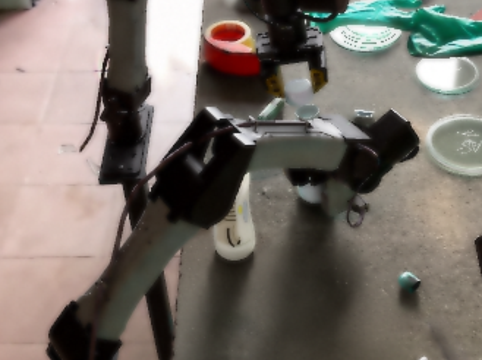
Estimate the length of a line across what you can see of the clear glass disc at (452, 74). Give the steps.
True size ≈ 12.1 cm
Endpoints: (416, 74), (479, 74)
Size in the image = 479 − 416 = 63 px
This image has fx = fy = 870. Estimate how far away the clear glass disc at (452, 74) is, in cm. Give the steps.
Distance = focal length × true size ÷ size in the image = 870 × 12.1 ÷ 63 = 167.1 cm
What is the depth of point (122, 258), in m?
1.11
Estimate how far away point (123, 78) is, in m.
1.47
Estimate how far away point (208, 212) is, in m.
1.08
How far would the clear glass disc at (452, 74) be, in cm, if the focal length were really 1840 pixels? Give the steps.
Distance = focal length × true size ÷ size in the image = 1840 × 12.1 ÷ 63 = 353.4 cm
